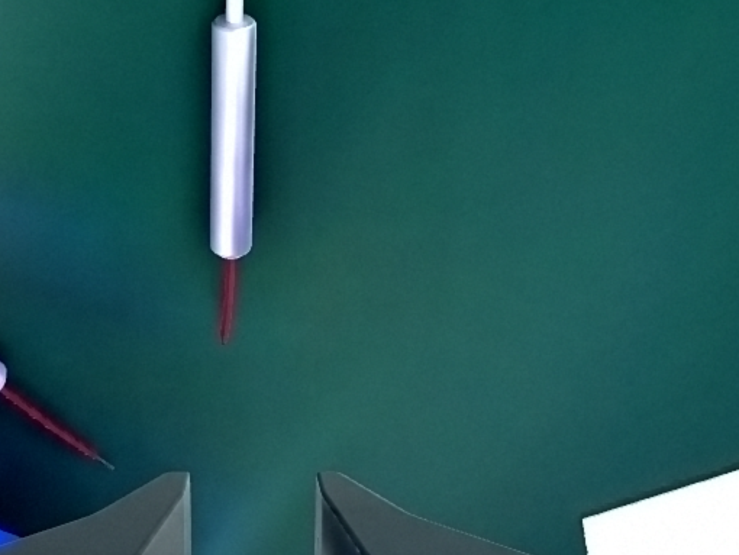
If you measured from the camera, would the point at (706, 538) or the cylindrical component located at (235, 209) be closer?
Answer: The cylindrical component located at (235, 209).
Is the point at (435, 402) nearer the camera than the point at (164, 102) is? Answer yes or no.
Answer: No.
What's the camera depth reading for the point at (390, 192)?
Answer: About 0.262 m.
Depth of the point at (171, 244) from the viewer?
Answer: About 0.257 m.
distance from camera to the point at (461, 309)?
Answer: About 0.277 m.
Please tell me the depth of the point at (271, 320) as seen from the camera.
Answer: About 0.269 m.
